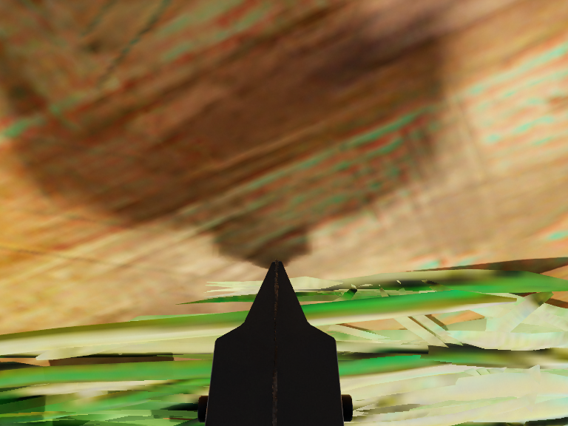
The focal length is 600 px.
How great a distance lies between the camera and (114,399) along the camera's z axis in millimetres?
182

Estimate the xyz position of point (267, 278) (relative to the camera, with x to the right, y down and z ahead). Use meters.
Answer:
(-0.004, 0.016, 0.143)

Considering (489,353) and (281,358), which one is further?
(489,353)

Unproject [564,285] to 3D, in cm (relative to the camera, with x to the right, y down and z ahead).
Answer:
(7.2, 1.9, 15.4)

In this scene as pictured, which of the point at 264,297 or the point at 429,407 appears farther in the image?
the point at 429,407

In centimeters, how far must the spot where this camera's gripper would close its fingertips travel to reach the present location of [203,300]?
2.4

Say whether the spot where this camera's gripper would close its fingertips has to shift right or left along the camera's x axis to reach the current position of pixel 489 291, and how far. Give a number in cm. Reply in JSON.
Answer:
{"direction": "right", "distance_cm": 5.7}

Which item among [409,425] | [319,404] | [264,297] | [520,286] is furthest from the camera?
[409,425]

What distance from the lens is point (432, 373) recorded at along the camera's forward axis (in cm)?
18.0

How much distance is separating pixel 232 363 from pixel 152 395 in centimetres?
7.9

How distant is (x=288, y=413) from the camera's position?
10.6cm

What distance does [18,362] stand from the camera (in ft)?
0.575

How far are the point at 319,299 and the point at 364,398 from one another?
0.138ft

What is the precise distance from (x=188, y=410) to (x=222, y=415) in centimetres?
8.9

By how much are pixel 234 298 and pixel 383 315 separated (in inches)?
1.58

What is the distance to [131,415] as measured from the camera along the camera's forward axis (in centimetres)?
19.0

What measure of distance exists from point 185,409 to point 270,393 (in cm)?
8.7

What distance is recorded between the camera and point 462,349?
0.568 feet

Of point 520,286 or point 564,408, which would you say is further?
point 564,408

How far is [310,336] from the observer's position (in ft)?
0.399

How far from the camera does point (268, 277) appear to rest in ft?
0.470

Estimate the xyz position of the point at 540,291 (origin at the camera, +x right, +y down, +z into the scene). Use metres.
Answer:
(0.068, 0.021, 0.158)

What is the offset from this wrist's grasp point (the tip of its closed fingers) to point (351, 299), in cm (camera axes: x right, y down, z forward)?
(2.0, 1.1, 0.7)

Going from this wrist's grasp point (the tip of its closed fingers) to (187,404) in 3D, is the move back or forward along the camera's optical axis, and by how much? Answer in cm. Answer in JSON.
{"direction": "forward", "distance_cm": 3.0}

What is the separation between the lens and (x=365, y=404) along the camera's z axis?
7.24 inches

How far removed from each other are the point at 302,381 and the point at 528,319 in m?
0.085

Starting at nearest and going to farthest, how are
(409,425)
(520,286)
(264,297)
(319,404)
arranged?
(319,404) < (264,297) < (520,286) < (409,425)
